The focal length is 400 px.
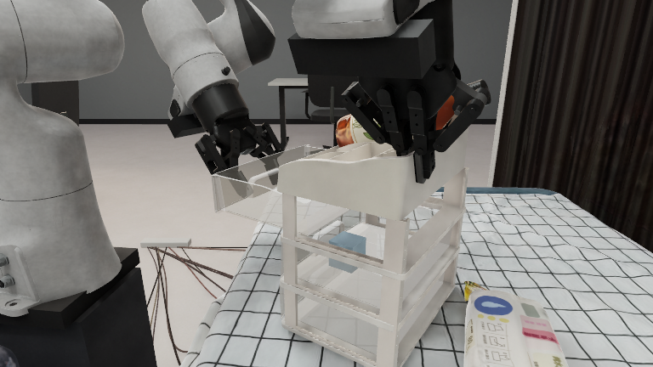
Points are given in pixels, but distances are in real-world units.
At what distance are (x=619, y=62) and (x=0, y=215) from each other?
50.60 inches

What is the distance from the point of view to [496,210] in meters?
0.878

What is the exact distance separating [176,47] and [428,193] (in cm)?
42.1

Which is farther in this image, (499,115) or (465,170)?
(499,115)

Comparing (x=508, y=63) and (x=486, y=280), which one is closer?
(x=486, y=280)

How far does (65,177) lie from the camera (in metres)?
0.512

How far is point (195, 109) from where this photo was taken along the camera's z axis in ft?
1.962

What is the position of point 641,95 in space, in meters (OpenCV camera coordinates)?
(0.777, -0.217, 0.986)

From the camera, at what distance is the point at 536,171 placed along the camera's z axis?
1175 mm

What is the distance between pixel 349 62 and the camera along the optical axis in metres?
0.250

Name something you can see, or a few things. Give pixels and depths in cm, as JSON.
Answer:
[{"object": "white organizer", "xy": [384, 285], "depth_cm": 40.2}]

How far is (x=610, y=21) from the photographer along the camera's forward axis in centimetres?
98.1

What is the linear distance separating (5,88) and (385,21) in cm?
46.0

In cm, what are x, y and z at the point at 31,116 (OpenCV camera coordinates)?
(-35.0, -7.9, 47.4)

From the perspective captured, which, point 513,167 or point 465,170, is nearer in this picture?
point 465,170

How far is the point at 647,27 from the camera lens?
943 mm

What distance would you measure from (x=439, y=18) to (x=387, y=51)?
6.4 cm

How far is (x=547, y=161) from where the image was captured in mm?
1151
